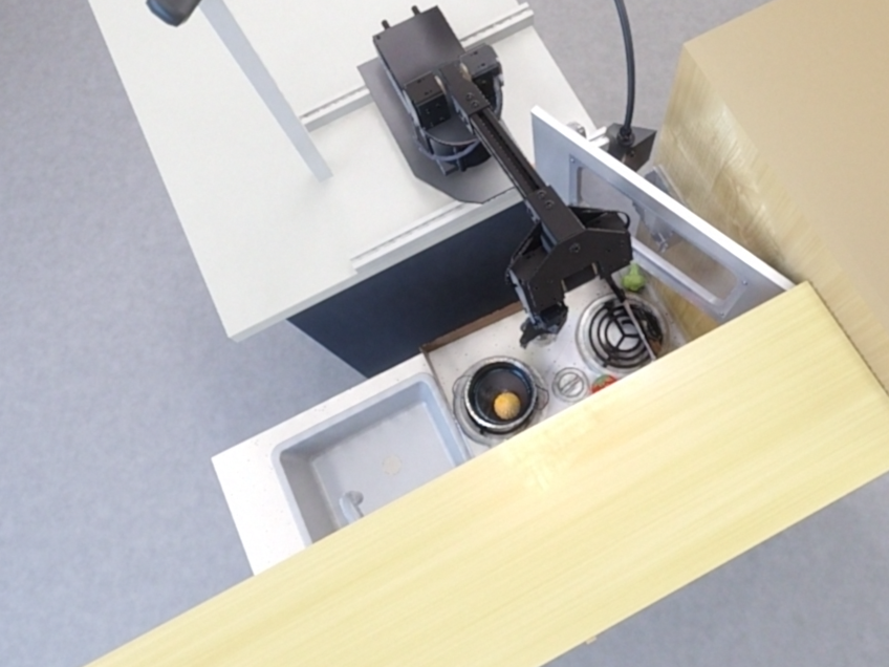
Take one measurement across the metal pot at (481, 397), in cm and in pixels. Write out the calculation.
Physical span ~ 9.7 cm
Edges: (475, 418), (526, 369)
Apparent span = sqrt((526 - 475)**2 + (418 - 369)**2) = 71 px
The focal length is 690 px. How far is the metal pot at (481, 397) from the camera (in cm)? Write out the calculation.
Depth = focal length * physical span / apparent span = 690 * 9.7 / 71 = 94.3 cm
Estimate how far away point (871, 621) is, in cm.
143.6
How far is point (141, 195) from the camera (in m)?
1.823
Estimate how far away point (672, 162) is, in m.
0.744
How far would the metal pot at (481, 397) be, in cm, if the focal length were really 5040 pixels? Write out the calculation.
Depth = focal length * physical span / apparent span = 5040 * 9.7 / 71 = 688.6 cm
